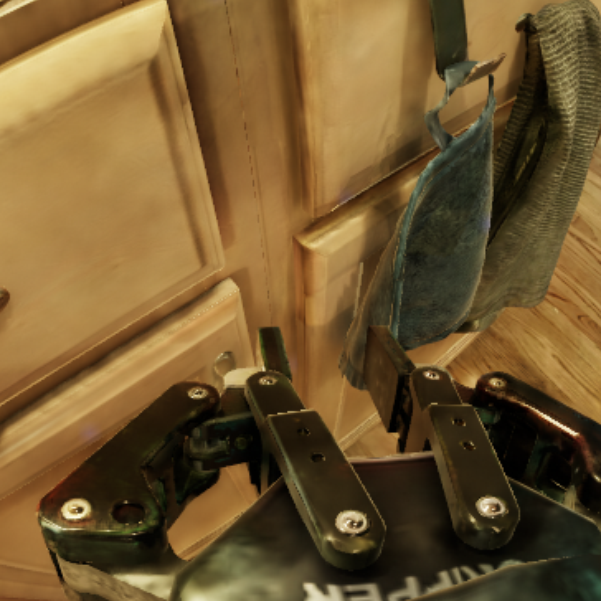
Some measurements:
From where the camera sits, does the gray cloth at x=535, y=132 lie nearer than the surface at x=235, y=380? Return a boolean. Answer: false
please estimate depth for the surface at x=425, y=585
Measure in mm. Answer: around 67 mm
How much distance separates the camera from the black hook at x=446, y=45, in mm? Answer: around 205 mm
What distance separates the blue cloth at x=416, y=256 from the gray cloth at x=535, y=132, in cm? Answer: around 14 cm
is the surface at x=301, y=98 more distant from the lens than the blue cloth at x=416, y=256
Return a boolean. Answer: false
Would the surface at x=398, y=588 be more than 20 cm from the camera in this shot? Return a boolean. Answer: false
